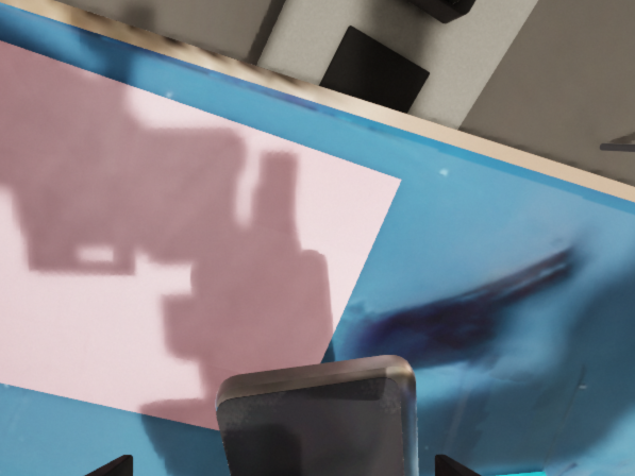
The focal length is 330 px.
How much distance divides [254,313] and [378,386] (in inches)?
4.05

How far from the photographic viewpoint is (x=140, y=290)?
0.200 meters

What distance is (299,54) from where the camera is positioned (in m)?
0.635

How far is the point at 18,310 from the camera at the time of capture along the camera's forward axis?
0.195 metres

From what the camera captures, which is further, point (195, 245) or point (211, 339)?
point (211, 339)

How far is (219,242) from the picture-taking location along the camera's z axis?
19.4cm

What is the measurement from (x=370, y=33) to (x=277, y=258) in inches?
24.77

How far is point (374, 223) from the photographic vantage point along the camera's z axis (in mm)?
202

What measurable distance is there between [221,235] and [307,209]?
53 mm

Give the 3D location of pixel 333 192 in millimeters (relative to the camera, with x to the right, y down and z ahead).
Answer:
(8, -29, 191)

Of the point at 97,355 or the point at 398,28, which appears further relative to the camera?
the point at 398,28

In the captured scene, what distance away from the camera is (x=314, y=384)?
132 mm

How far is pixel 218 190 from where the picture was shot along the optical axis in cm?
18.1

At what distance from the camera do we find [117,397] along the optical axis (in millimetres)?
229

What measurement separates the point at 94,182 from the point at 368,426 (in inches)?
7.08

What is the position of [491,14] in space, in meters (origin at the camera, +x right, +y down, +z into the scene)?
(0.353, -0.466, 0.653)

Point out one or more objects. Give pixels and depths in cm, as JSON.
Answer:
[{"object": "pink paper sheet", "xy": [80, 265], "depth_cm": 18.8}]

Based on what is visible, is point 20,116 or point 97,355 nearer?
point 20,116
